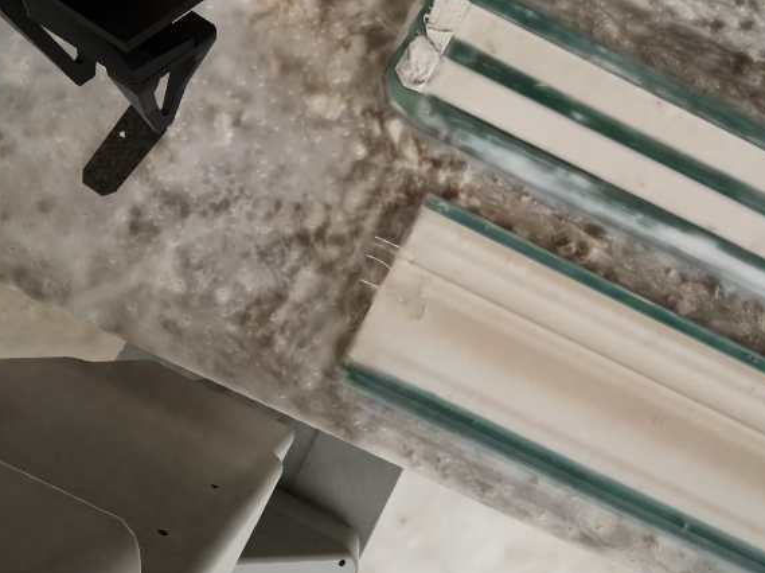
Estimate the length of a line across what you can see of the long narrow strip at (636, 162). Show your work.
Physical size ~ 12.3 cm
Endpoints: (607, 222), (676, 84)
Size in pixels = sqrt((676 - 607)**2 + (222 - 84)**2) = 154 px
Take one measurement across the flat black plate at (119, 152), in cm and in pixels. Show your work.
Physical size ~ 3.0 cm
Endpoints: (103, 140), (137, 165)
Size in pixels = sqrt((137 - 103)**2 + (165 - 140)**2) = 42 px
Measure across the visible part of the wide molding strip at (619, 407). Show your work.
Physical size ~ 14.8 cm
Endpoints: (581, 488), (666, 308)
Size in pixels = sqrt((666 - 581)**2 + (488 - 308)**2) = 199 px
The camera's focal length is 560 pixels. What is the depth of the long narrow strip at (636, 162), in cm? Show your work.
Depth = focal length * physical size / size in pixels = 560 * 12.3 / 154 = 44.7 cm
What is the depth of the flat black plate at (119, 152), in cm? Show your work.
Depth = focal length * physical size / size in pixels = 560 * 3.0 / 42 = 40.0 cm
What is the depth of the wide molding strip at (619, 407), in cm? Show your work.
Depth = focal length * physical size / size in pixels = 560 * 14.8 / 199 = 41.6 cm
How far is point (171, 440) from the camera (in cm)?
34.1
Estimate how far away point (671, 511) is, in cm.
41.2
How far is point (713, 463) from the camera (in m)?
0.42
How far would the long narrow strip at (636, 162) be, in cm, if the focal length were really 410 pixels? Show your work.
Depth = focal length * physical size / size in pixels = 410 * 12.3 / 154 = 32.7 cm
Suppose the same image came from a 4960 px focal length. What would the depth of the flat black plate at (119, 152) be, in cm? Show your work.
Depth = focal length * physical size / size in pixels = 4960 * 3.0 / 42 = 354.3 cm
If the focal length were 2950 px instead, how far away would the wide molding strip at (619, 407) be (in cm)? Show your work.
Depth = focal length * physical size / size in pixels = 2950 * 14.8 / 199 = 219.4 cm
